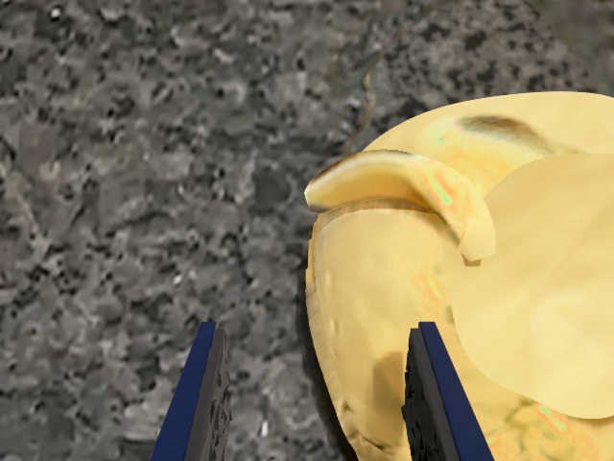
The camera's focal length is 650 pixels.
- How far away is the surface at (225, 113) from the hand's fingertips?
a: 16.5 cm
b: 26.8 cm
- a
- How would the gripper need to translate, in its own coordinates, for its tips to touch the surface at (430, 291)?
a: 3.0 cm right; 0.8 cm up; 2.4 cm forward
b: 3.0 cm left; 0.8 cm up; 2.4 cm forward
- a
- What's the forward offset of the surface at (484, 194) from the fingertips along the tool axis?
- 2.8 cm
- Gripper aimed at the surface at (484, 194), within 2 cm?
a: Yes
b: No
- b
